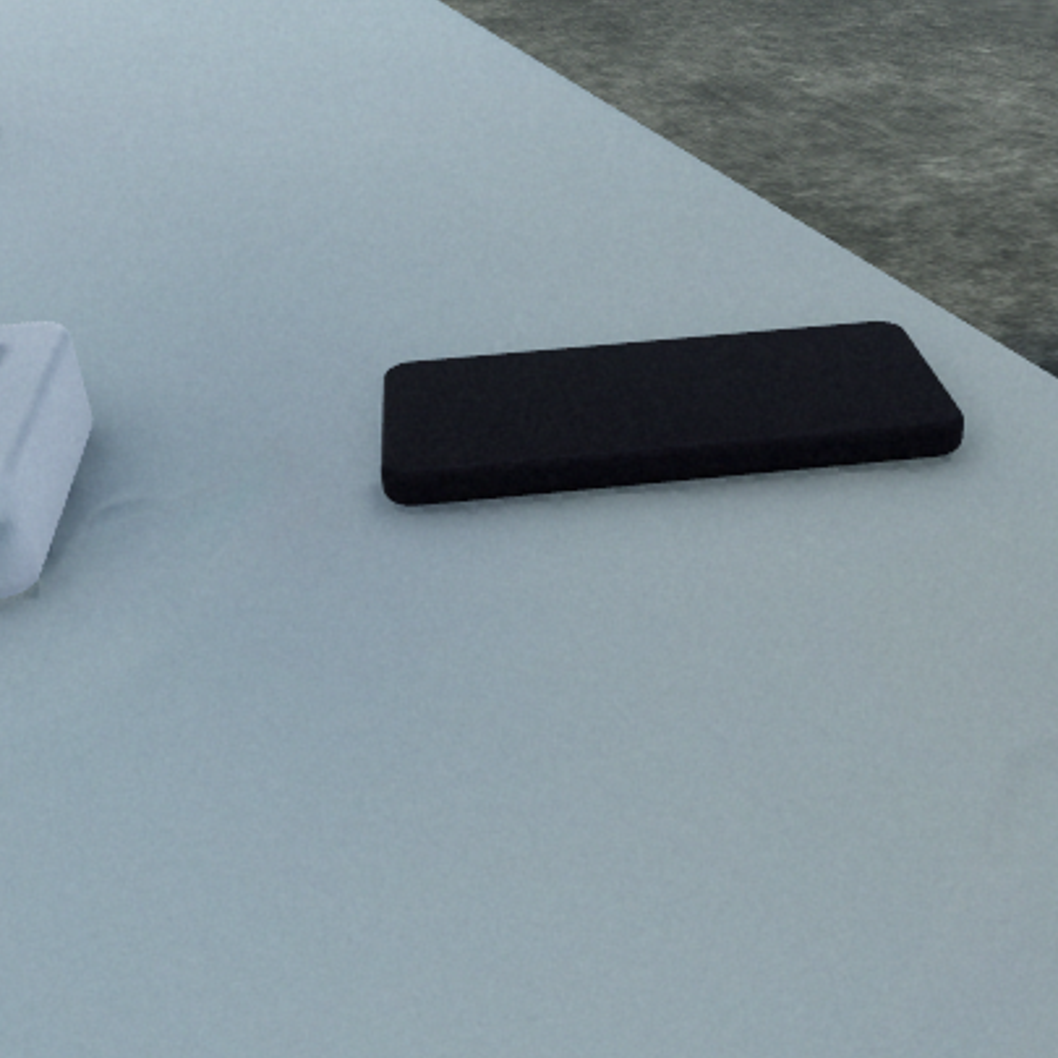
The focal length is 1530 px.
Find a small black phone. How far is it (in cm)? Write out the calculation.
Position in the image: (761, 390)
Edges: (381, 436), (941, 384)
Span in the image = sqrt((941 - 381)**2 + (436 - 384)**2) = 562 px
Real span ~ 13.8 cm
Distance = focal length * real span / span in the image = 1530 * 13.8 / 562 = 37.6 cm
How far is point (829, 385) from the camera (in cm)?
38.0
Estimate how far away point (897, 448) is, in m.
0.361
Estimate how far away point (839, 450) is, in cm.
36.0
